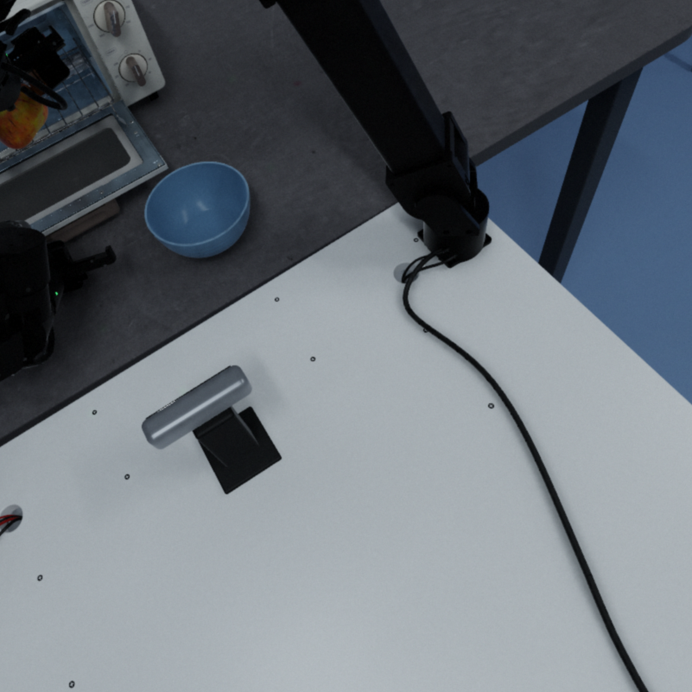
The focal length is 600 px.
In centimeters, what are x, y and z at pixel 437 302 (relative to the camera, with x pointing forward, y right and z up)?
(61.1, 8.8, 4.4)

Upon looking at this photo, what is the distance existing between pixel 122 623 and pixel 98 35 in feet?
2.102

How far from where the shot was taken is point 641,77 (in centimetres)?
176.5

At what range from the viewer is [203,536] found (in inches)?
21.13

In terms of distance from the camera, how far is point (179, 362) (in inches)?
24.06

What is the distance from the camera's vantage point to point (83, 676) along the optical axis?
1.637ft

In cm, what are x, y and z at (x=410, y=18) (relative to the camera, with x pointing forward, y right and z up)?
(82.8, 9.1, 46.0)

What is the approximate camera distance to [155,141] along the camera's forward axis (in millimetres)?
768

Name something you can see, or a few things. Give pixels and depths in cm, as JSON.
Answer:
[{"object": "blue bowl", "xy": [210, 199], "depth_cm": 69.2}]

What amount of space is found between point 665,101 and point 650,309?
67.2 centimetres

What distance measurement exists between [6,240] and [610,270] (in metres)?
1.356

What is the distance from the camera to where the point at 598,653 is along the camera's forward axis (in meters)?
0.481

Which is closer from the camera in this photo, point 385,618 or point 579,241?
point 385,618

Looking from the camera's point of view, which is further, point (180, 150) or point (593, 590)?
point (180, 150)

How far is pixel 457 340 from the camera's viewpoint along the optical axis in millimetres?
592

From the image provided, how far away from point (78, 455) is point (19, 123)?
0.367 meters

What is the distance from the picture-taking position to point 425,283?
0.621 meters

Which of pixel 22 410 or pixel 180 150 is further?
pixel 180 150
